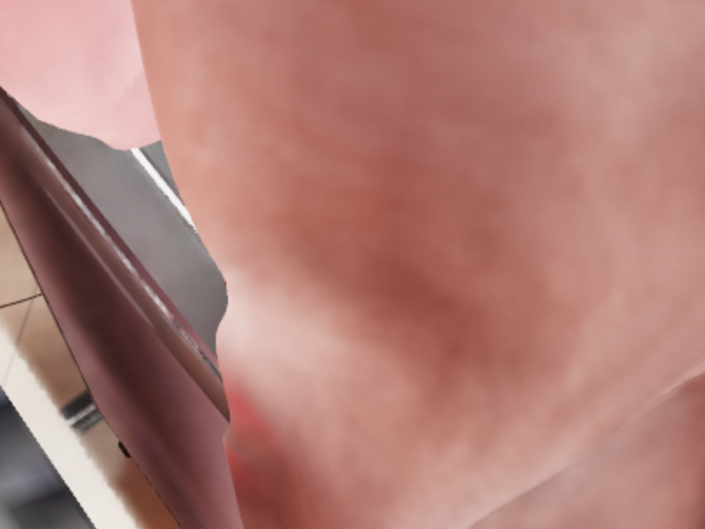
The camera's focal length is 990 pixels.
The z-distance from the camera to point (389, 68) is 4.3in.
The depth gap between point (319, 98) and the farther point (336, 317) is 2.1in.
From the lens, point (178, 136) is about 4.5in away.
